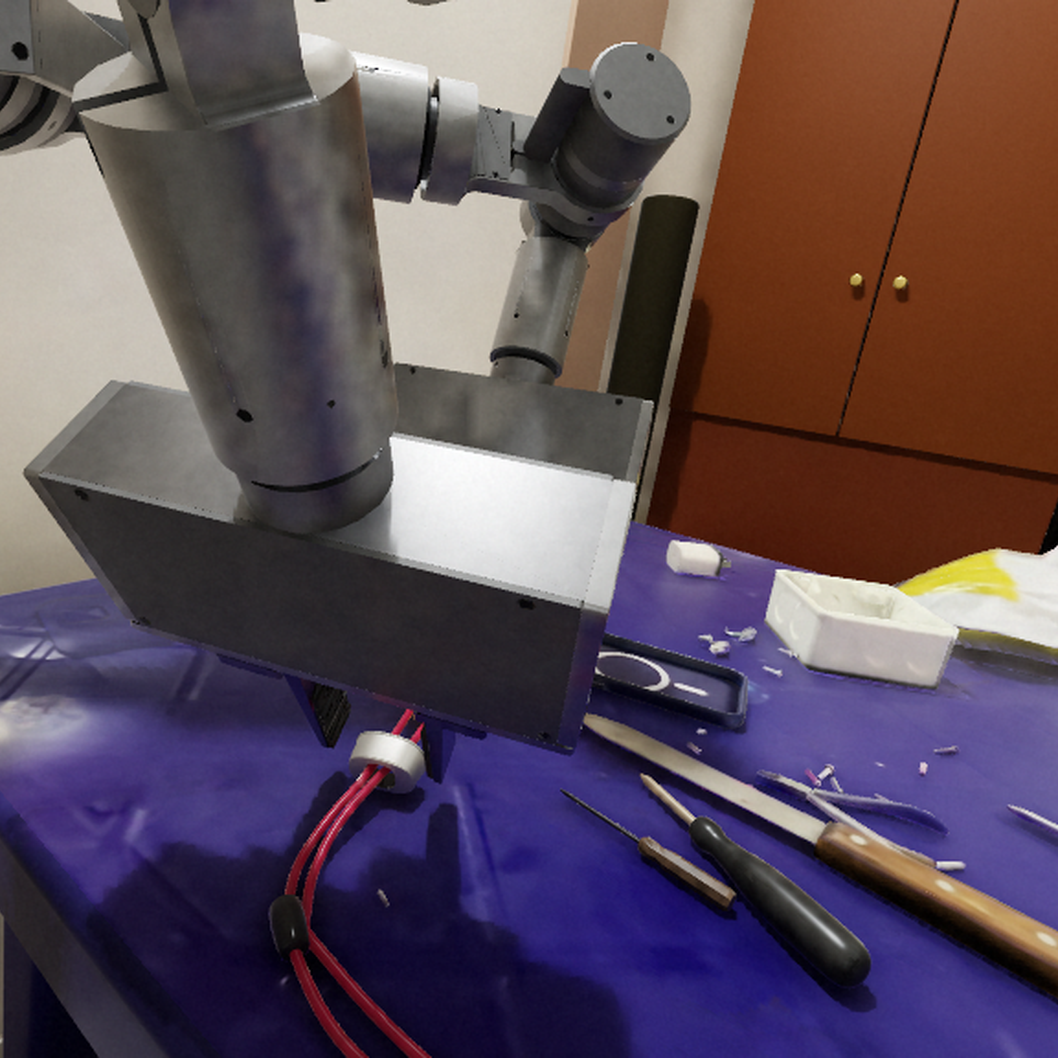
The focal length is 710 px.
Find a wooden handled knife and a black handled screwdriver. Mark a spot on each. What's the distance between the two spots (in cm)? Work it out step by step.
Wooden handled knife: pixel (899, 884), depth ~ 29.7 cm
Black handled screwdriver: pixel (781, 904), depth ~ 27.3 cm
Offset across the image ~ 6.1 cm
Depth offset = 29.7 - 27.3 = 2.4 cm
Distance = sqrt(offset across the image**2 + depth offset**2) = sqrt(6.1**2 + 2.4**2) = 6.6 cm
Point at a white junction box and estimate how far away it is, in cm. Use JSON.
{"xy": [900, 634], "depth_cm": 52.0}
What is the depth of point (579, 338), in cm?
127.1
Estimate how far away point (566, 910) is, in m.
0.275
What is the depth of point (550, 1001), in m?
0.235
